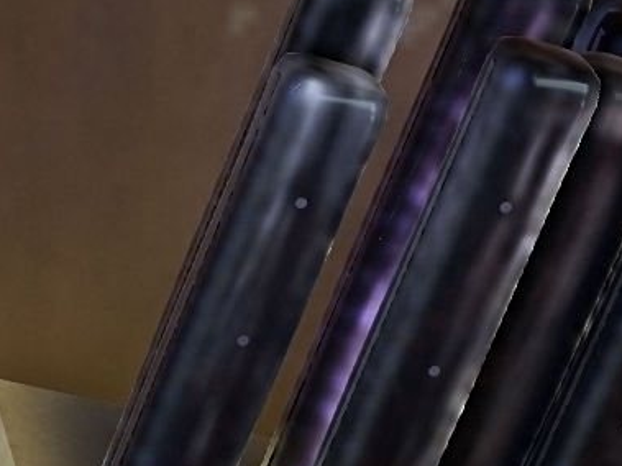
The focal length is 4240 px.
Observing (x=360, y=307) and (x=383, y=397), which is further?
(x=360, y=307)

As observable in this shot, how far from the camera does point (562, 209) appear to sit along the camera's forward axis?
70.3cm

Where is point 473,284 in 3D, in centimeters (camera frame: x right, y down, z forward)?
(2.6, 0.8, 68.6)

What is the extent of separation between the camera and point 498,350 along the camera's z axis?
71.2 centimetres

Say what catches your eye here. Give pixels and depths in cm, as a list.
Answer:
- black-handled knife (470,292): 68.7 cm

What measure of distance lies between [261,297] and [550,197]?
0.170 ft

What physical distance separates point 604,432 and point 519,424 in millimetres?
20

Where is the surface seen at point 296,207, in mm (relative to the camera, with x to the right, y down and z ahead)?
(-2, -4, 692)

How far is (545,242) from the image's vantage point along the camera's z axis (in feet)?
2.312

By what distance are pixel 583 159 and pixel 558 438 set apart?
0.047m

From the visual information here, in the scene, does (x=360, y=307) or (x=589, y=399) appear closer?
(x=589, y=399)

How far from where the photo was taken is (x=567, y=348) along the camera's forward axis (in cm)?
71.5

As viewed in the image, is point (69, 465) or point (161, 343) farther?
point (69, 465)

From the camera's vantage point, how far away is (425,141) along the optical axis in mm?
740

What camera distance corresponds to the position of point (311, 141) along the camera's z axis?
0.687 metres

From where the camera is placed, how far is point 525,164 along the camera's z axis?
0.679 metres

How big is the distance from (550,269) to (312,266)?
0.041m

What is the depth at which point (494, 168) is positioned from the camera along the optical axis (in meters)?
0.678
